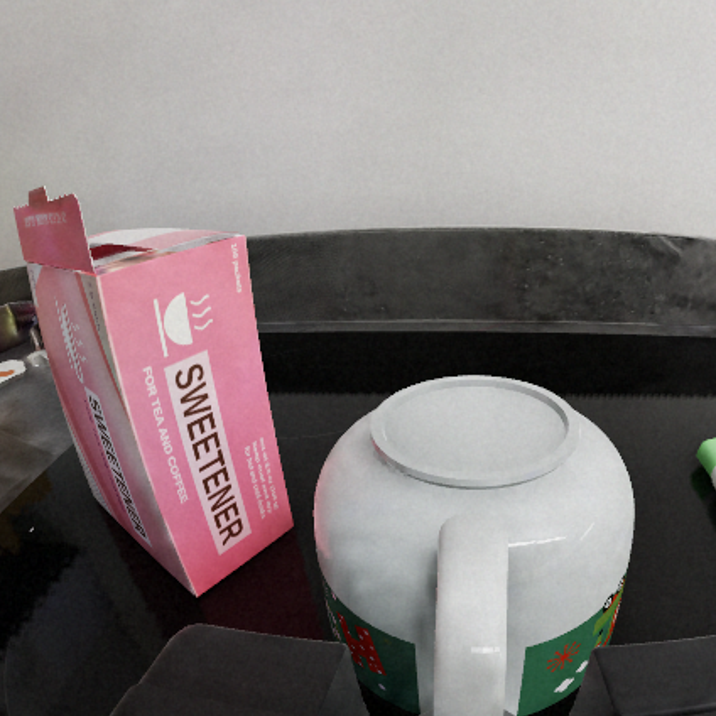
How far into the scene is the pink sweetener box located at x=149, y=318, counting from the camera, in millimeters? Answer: I'd say 185 mm.
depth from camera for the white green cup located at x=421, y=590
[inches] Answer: Depth: 5.2 in.
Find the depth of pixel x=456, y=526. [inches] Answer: I'd say 5.3 in.
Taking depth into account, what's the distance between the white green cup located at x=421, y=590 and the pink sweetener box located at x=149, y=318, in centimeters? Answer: That's roughly 13.1 cm.
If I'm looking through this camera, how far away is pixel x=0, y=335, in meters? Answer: About 0.617 m.
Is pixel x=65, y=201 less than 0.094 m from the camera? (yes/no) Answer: No
